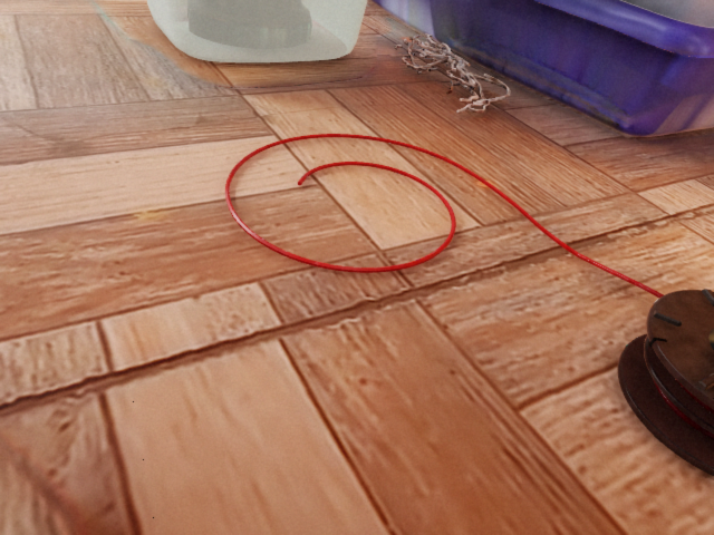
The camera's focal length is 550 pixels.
Prompt: Tell me how far into the scene the tangled strands at (424,68) sits, measured from the camera.
Response: About 36.0 centimeters.

Prompt: How far is the spot at (648,378) located from the spot at (626,446)?
Response: About 2.6 centimeters.

Prompt: Out of the spot at (34,284) and the spot at (406,84), which one is the farther away?
Response: The spot at (406,84).

Prompt: What depth would a depth sensor at the camera report for the spot at (634,372)?
Response: About 16.6 centimeters.

Prompt: quick check: the spot at (648,378) or the spot at (468,470) closer to cam?
Response: The spot at (468,470).

Prompt: What is the direct line distance between the tangled strands at (424,68) and the spot at (468,470)?
Response: About 28.9 centimeters.

Prompt: How far is the spot at (634,372) located from the spot at (406,84)?
Response: About 24.3 centimeters.

